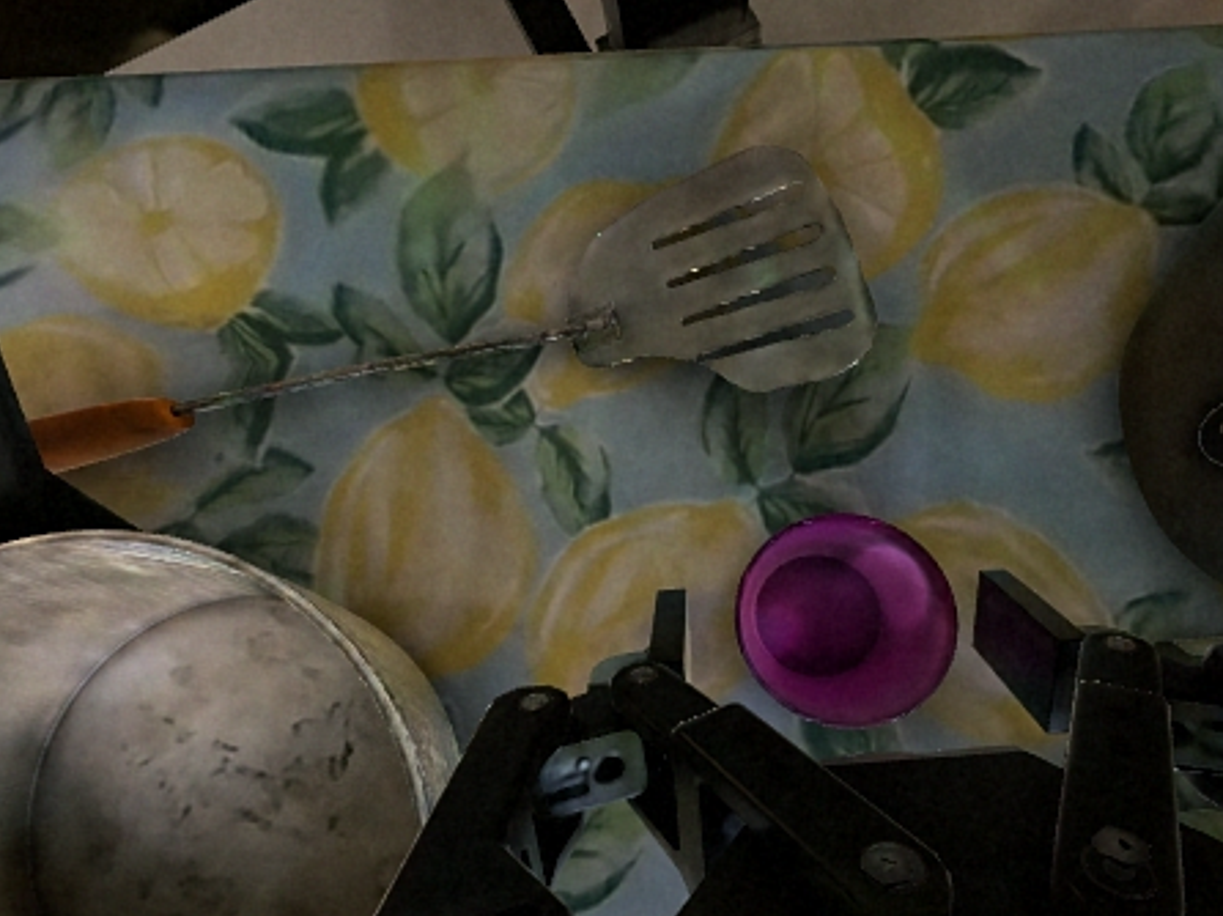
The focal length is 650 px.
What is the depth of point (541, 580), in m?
0.21
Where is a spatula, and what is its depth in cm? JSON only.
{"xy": [626, 272], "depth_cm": 20.0}
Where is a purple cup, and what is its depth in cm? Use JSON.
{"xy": [826, 615], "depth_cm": 20.2}
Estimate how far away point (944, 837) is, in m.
0.08
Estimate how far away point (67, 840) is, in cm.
19.7
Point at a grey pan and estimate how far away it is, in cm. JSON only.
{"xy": [47, 900], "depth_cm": 19.5}
